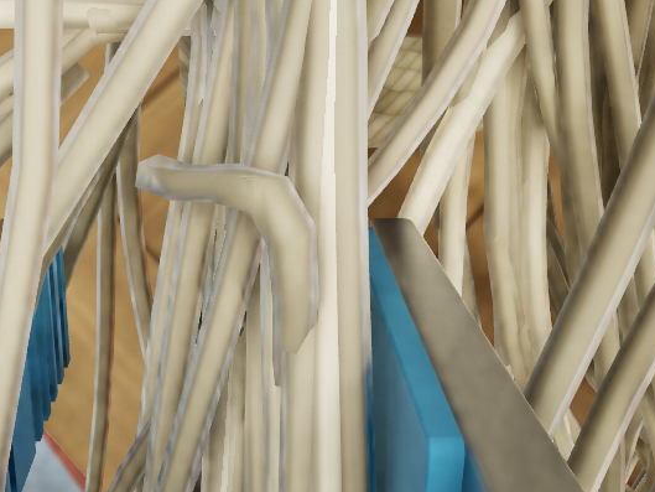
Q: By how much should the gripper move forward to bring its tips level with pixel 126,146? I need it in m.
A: 0.015
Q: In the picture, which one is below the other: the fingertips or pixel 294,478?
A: pixel 294,478
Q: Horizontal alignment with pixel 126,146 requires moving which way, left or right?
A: left
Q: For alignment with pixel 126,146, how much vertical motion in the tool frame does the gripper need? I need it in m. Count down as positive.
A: -0.017
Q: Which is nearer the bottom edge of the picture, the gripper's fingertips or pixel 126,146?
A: the gripper's fingertips
